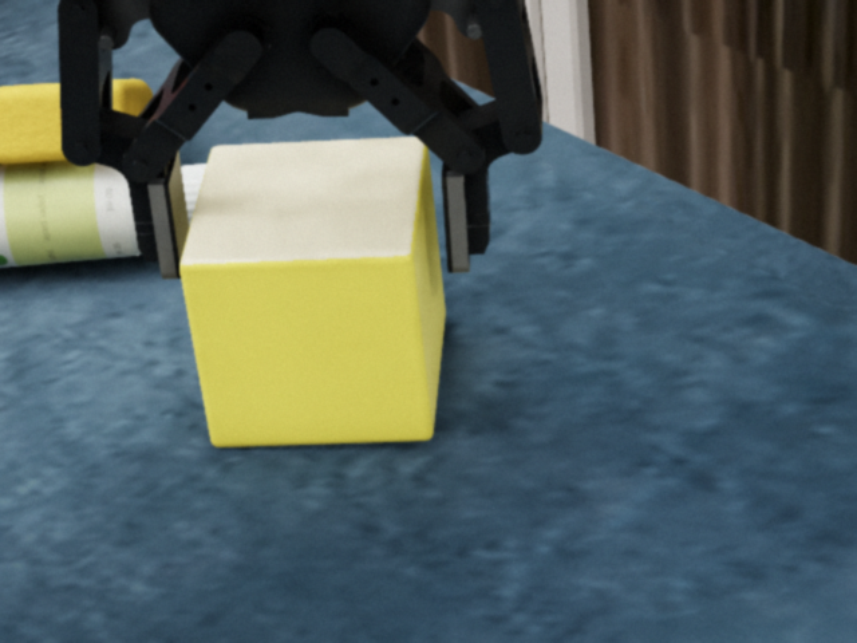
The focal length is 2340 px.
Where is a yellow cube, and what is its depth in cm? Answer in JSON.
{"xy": [360, 300], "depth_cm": 71.9}
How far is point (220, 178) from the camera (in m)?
0.755
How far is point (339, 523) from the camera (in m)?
0.722
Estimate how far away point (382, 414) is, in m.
0.744
